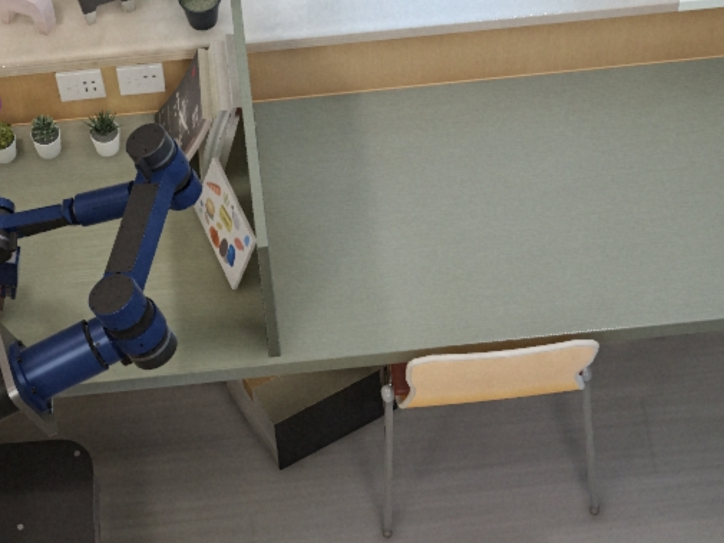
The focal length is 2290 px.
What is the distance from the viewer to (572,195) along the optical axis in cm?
446.5

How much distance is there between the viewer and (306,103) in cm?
459.2

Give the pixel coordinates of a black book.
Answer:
(191, 115)

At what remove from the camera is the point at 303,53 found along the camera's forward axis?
4.477m

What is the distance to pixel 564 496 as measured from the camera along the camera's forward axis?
4.931m

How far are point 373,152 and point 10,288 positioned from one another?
0.768 meters

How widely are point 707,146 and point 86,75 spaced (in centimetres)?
122.6

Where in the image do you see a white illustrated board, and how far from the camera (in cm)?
(238,235), 430.8 cm

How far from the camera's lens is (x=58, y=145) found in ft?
14.803

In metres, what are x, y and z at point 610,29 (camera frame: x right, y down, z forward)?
(0.489, -0.478, 4.513)

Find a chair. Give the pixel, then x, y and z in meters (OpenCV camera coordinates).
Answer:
[453,376], at (0.172, 0.196, 4.295)

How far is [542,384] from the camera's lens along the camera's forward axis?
4.482m

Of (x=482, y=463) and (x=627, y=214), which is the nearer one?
(x=627, y=214)

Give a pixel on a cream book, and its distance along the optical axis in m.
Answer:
(215, 47), 4.373 m

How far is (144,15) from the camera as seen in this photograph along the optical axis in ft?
14.628

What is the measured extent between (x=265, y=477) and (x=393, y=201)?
818 mm

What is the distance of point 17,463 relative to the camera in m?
4.580

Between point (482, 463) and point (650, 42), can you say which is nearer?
point (650, 42)

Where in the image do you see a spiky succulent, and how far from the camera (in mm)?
[105, 143], 4486 mm

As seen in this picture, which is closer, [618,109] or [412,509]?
[618,109]

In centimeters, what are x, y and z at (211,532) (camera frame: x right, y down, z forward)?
(-32.3, 56.0, 490.6)

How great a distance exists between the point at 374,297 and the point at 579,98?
2.019ft
